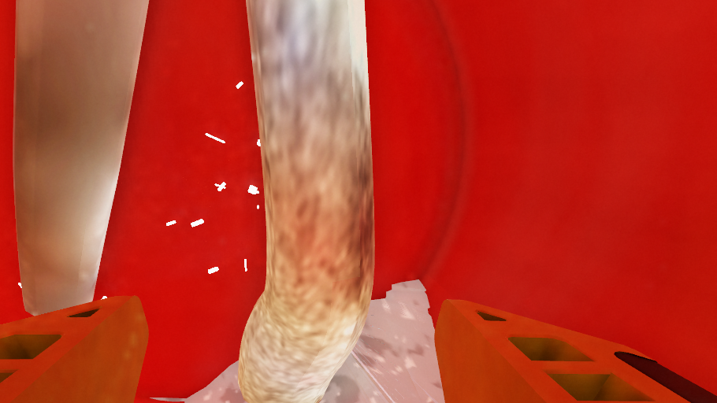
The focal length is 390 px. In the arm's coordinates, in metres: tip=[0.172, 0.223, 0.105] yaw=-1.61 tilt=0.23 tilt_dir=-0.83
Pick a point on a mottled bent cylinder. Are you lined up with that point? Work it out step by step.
Mottled bent cylinder: at (320, 32)
Going straight down, the gripper lands at: (277, 244)
Offset right in the picture ≈ 0.012 m
Offset up in the picture ≈ 0.063 m
Picture right, in the arm's axes = (cos(yaw), sin(yaw)) = (cos(-1.61), sin(-1.61)) = (-0.039, -0.999)
Picture up, in the arm's axes = (-sin(yaw), cos(yaw)) = (0.999, -0.039)
Move = offset right * picture right + offset up * picture up = 0.012 * (-0.039, -0.999) + 0.063 * (0.999, -0.039) = (0.062, -0.014) m
Target = tip + move = (0.172, 0.223) + (0.062, -0.014) = (0.234, 0.209) m
Distance to move = sqrt(0.062^2 + (-0.014)^2) = 0.064 m
Lined up (within 0.02 m)? 0.064 >= 0.02, so no
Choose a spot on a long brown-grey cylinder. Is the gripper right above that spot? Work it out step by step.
Long brown-grey cylinder: at (73, 157)
Going straight down, the gripper lands at: (277, 244)
Offset right in the picture ≈ -0.057 m
Offset up in the picture ≈ 0.030 m
Picture right, in the arm's axes = (cos(yaw), sin(yaw)) = (cos(-1.61), sin(-1.61)) = (-0.039, -0.999)
Picture up, in the arm's axes = (-sin(yaw), cos(yaw)) = (0.999, -0.039)
Move = offset right * picture right + offset up * picture up = -0.057 * (-0.039, -0.999) + 0.030 * (0.999, -0.039) = (0.032, 0.056) m
Target = tip + move = (0.172, 0.223) + (0.032, 0.056) = (0.204, 0.279) m
Distance to move = sqrt(0.032^2 + 0.056^2) = 0.064 m
Lined up (within 0.02 m)? 0.064 >= 0.02, so no
